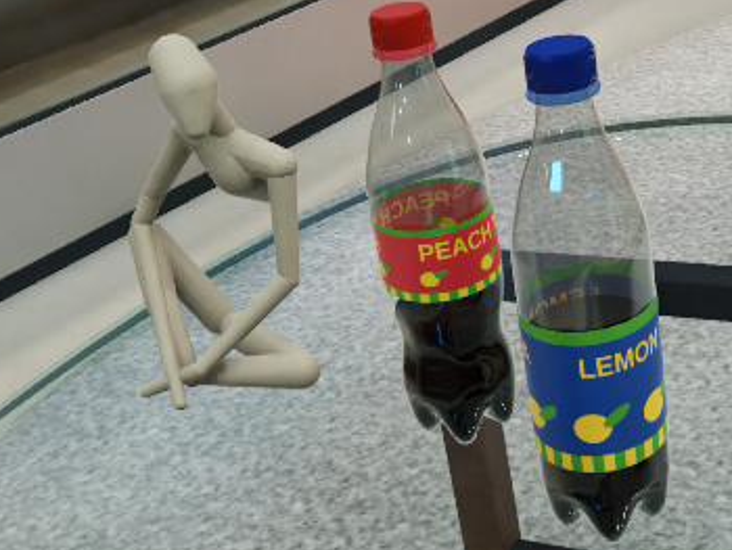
distance from camera to the clear bottle at pixel (590, 392)	53.1 centimetres
which farther the beige figure ornament at pixel (270, 170) vs pixel (95, 214)	Pixel (95, 214)
d(the beige figure ornament at pixel (270, 170), the clear bottle at pixel (590, 392))	25.2 centimetres
which farther pixel (281, 367) vs pixel (459, 279)	Pixel (281, 367)
